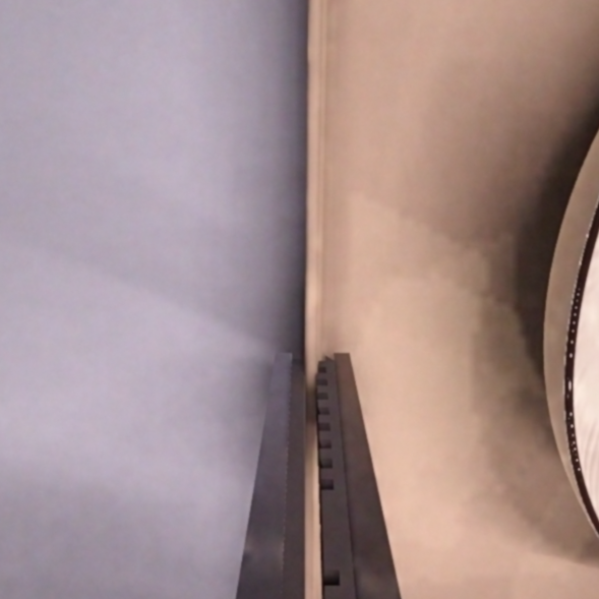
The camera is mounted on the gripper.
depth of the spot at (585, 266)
75 mm
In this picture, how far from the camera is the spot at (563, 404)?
83 mm
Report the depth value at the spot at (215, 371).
115 mm
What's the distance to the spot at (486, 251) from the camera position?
107 mm
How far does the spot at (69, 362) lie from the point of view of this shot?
107 mm
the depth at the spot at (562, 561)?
140 mm
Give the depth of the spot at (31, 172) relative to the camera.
95 mm
